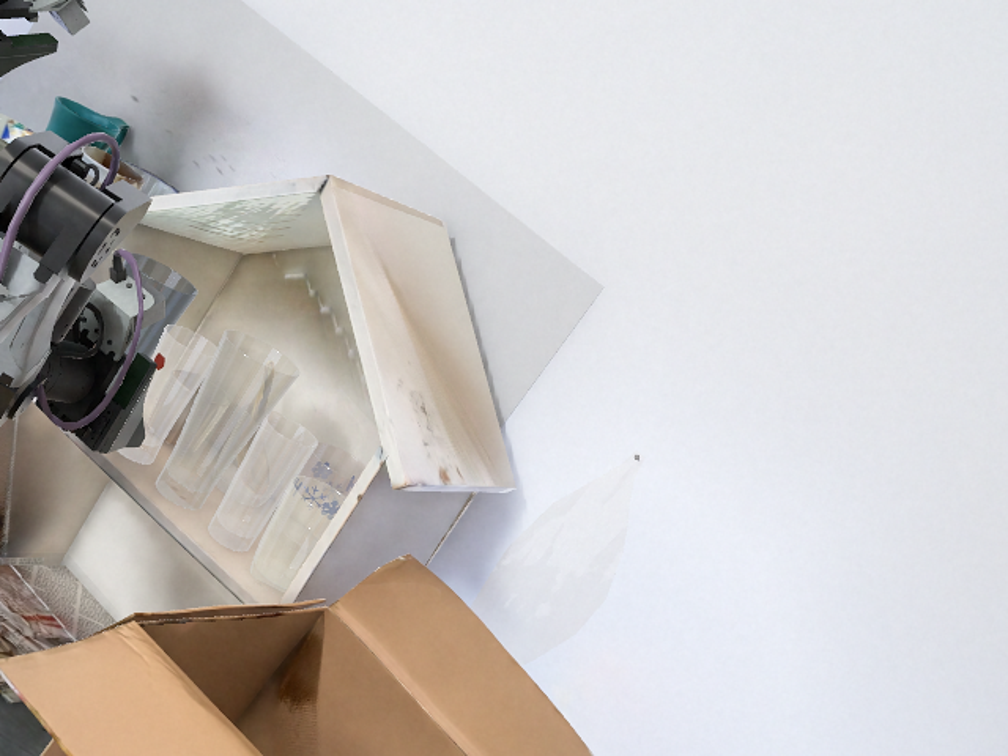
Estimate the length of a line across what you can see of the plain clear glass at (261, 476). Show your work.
Actual size ≈ 14.1 cm
Edges: (218, 541), (297, 422)
Apparent size = √((297 - 218)² + (541 - 422)²) = 143 px
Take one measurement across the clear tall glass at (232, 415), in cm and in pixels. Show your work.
Actual size ≈ 18.6 cm
Edges: (190, 510), (265, 343)
Apparent size = √((265 - 190)² + (510 - 343)²) = 183 px
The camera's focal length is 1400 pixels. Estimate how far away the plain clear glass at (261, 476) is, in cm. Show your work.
Depth = focal length × actual size / apparent size = 1400 × 14.1 / 143 = 138.0 cm
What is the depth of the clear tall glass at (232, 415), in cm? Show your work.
Depth = focal length × actual size / apparent size = 1400 × 18.6 / 183 = 142.3 cm
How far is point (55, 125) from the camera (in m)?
1.650
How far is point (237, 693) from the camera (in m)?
1.272
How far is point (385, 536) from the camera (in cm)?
137.5
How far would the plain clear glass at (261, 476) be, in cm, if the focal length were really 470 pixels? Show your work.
Depth = focal length × actual size / apparent size = 470 × 14.1 / 143 = 46.3 cm
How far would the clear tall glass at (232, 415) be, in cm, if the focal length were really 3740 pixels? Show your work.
Depth = focal length × actual size / apparent size = 3740 × 18.6 / 183 = 380.1 cm
